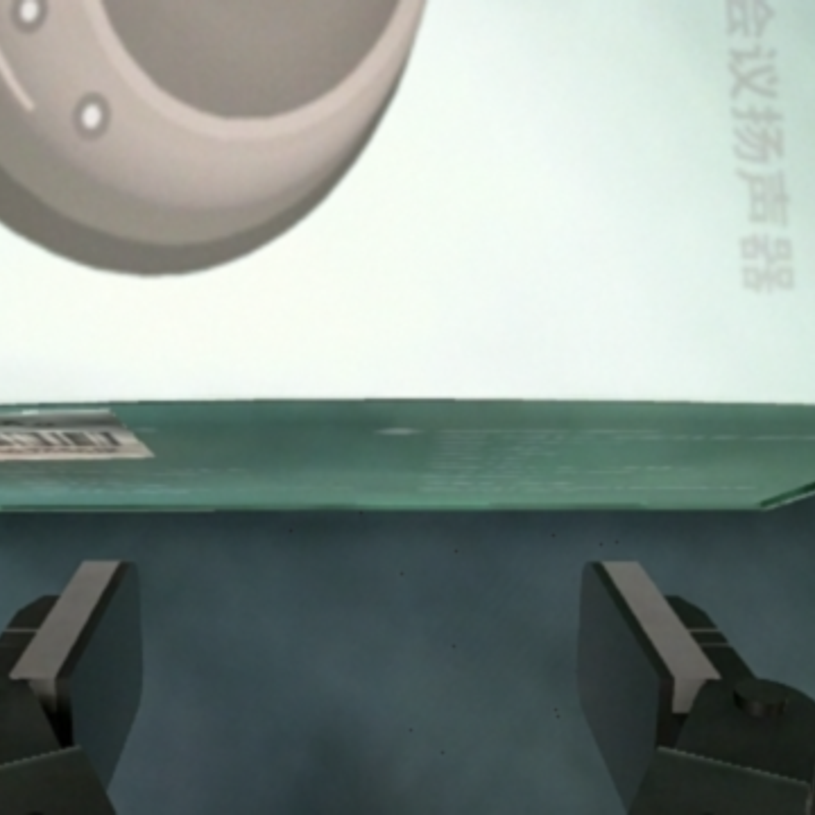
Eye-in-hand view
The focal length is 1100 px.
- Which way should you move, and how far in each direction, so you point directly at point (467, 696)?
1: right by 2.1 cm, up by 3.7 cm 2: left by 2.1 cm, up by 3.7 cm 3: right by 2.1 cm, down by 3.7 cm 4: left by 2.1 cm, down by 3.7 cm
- 3: right by 2.1 cm, down by 3.7 cm
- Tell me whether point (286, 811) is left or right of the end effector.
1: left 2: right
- 1: left
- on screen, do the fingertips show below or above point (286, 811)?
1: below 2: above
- 2: above
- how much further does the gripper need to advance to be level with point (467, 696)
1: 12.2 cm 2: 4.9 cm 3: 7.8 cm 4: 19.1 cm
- 2: 4.9 cm
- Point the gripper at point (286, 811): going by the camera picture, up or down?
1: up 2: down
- 2: down
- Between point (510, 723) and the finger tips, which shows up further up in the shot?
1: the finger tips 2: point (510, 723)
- 1: the finger tips
